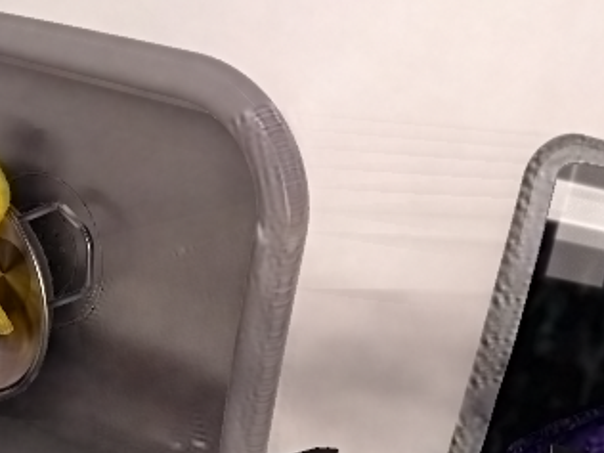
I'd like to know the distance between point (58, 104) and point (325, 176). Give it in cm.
That's roughly 13.7 centimetres.

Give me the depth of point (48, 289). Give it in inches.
That's 8.7 inches.

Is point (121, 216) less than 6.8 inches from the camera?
no

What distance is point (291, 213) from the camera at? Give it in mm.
151 millimetres or so.

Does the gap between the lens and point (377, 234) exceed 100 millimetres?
yes

